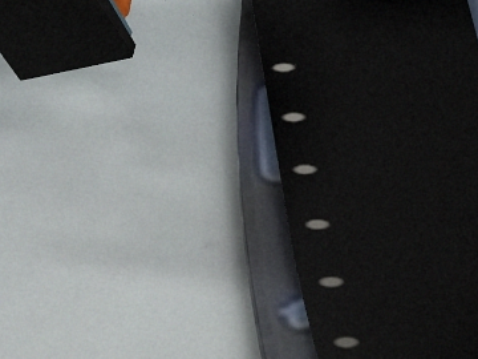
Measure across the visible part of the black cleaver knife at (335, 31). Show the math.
Real size ≈ 5.6 cm
Endpoints: (258, 44), (469, 9)
Size in pixels = sqrt((469 - 258)^2 + (44 - 9)^2) = 214 px
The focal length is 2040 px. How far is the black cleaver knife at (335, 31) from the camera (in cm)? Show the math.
Depth = focal length * real size / size in pixels = 2040 * 5.6 / 214 = 53.4 cm
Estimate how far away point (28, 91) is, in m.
0.532
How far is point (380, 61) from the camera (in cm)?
51.7
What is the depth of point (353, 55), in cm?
52.0
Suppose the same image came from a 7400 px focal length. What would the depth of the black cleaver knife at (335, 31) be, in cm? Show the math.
Depth = focal length * real size / size in pixels = 7400 * 5.6 / 214 = 193.6 cm
